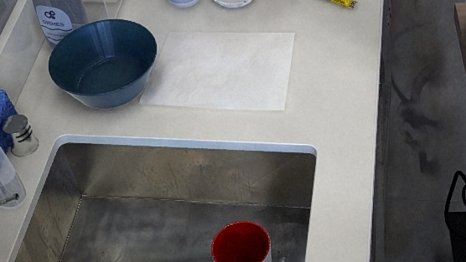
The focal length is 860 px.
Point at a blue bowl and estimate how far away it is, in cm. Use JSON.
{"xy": [82, 68], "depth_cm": 144.3}
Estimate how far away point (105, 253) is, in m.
1.39
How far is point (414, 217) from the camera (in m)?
2.21
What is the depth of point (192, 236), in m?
1.40
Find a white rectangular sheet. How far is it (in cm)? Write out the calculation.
Pixel: (255, 57)
Edges: (153, 70), (289, 71)
Apparent span = sqrt((289 - 153)^2 + (71 - 70)^2) = 136 px
Actual span: about 22.9 cm
Depth = focal length * actual span / apparent span = 860 * 22.9 / 136 = 144.8 cm
